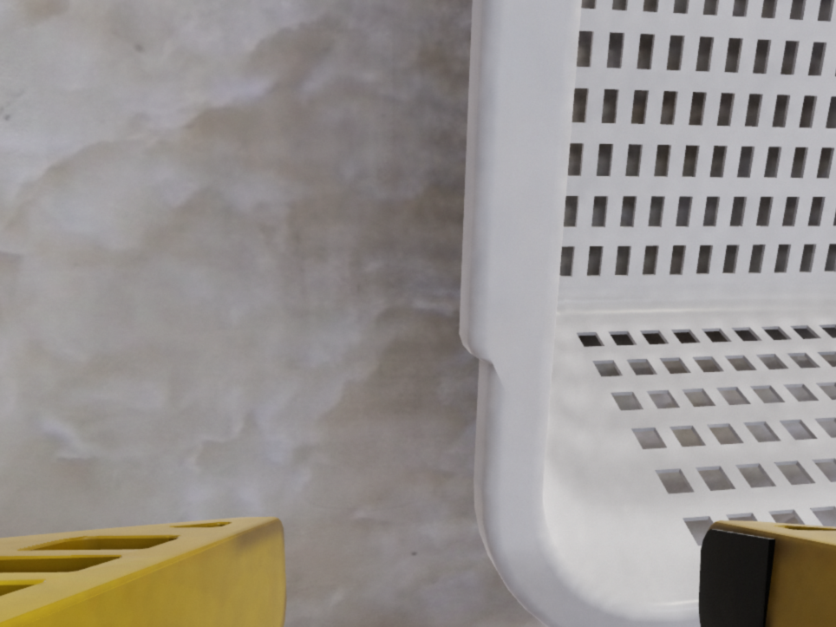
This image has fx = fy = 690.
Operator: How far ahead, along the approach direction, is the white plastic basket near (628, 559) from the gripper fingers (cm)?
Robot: 4.7
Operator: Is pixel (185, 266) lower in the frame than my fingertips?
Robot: no
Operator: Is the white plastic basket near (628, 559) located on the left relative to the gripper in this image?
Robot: no
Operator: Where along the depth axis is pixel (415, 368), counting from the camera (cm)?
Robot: 22.4
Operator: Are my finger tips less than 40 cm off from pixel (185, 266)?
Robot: yes
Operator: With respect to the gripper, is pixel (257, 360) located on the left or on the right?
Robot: left
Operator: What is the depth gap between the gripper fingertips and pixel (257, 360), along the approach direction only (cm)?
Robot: 12.6
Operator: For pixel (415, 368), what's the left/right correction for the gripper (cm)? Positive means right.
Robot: -1.4
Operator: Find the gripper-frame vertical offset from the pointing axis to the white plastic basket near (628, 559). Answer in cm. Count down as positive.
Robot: 2.6
